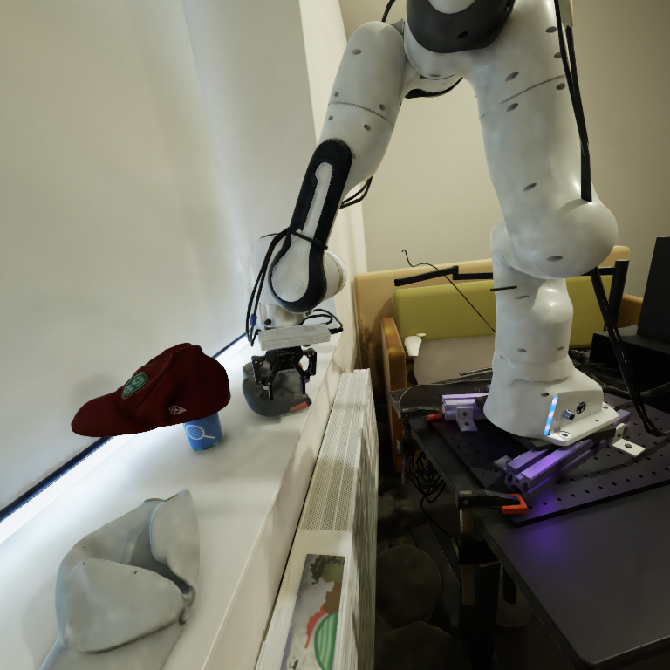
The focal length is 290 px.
Query: Give the depth of point (102, 400) relative to the camera. Say it as you would aloud.
Result: fifty-five centimetres
Query: How much distance separates the camera from the grey cap at (152, 584)? Say it as you would aloud.
Result: thirty-four centimetres
Query: In terms of distance to the camera, which is greater: the dark red cap at (175, 379) or point (139, 297)?
Result: point (139, 297)
Query: Give me the depth of the picture card at (309, 638). Say it as you would aloud.
Result: forty-four centimetres
Query: How far would I have to move to get from point (139, 297) to the dark red cap at (175, 379) in a straight line? Say it as you would aloud.
Result: thirty-five centimetres
Query: Of point (232, 0) and point (575, 319), which has the smaller depth?
Result: point (232, 0)
Query: More than 56 centimetres between the camera and point (147, 631)? Answer yes or no.
Result: no
